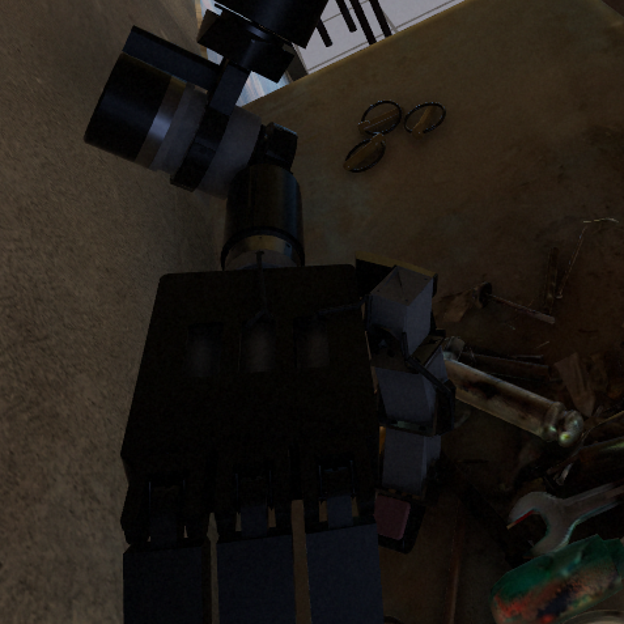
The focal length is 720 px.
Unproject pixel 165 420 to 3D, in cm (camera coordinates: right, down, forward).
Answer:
(-6.1, 4.5, 33.0)

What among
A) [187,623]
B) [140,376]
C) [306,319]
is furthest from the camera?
[306,319]

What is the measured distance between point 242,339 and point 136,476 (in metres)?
0.096

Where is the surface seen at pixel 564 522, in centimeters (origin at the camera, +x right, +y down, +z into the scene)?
(14.0, 11.7, 39.0)

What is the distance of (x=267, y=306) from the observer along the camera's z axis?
0.389 metres

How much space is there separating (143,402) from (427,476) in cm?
16.6

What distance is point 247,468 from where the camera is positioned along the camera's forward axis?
0.309 m

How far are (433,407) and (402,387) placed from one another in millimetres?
21

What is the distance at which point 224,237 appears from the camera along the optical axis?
0.457 m

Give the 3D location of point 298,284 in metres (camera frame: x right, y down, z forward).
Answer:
(-0.006, -0.016, 0.403)

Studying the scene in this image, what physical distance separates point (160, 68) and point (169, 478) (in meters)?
0.310

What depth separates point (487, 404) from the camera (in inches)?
18.38

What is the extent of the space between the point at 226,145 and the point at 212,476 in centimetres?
26.2

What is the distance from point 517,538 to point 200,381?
0.650 feet

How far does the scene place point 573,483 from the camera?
41.5 cm

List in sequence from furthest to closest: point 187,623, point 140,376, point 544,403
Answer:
point 544,403, point 140,376, point 187,623

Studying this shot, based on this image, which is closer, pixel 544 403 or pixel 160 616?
pixel 160 616

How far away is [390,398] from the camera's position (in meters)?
0.421

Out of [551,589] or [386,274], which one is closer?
[551,589]

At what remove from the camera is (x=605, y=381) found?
45.6cm

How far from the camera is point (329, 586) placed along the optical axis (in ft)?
0.966

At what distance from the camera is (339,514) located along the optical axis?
0.970 ft

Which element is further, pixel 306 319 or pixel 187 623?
pixel 306 319
